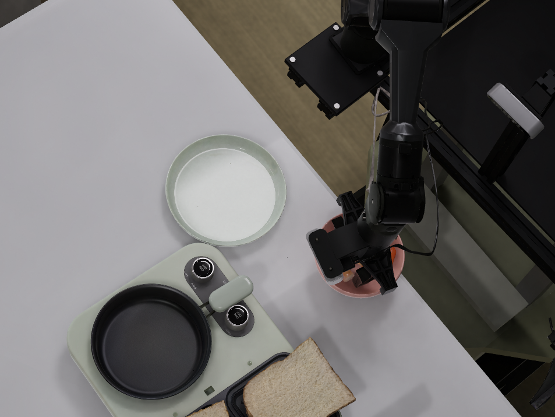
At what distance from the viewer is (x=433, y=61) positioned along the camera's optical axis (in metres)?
2.115

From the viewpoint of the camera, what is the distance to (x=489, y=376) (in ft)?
8.214

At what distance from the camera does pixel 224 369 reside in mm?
1785

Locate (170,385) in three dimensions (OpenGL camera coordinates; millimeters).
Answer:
(-146, -242, -1778)

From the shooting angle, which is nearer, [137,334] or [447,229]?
[137,334]

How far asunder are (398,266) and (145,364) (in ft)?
1.290

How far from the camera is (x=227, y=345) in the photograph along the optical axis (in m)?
1.799

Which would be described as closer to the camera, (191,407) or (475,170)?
(191,407)

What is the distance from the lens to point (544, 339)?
237.6 cm

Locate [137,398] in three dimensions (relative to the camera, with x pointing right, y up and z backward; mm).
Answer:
(-189, -256, -1756)

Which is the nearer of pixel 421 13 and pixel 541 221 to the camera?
pixel 421 13

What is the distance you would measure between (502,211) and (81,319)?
684mm

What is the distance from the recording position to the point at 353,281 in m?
1.890

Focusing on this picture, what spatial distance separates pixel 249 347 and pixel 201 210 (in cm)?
23.9

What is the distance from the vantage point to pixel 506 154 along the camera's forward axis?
76.82 inches

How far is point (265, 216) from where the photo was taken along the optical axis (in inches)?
76.28

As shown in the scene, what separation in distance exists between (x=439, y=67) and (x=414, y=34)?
481mm
